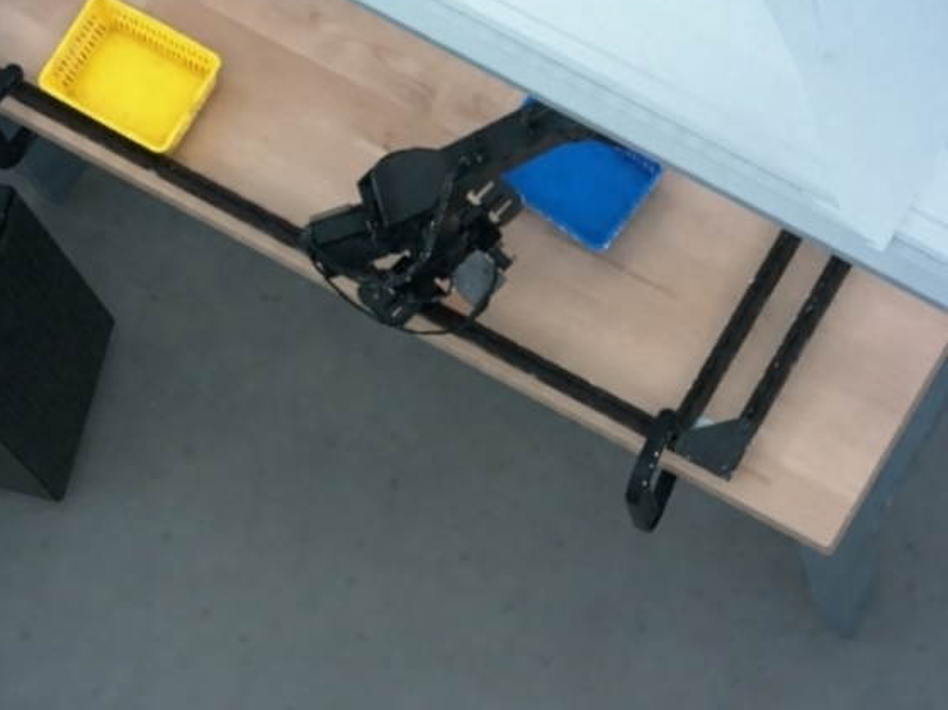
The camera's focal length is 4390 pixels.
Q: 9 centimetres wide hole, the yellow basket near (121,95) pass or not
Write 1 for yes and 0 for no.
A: 0
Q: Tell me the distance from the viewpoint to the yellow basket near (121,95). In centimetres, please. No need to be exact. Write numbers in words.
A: four hundred forty-two centimetres
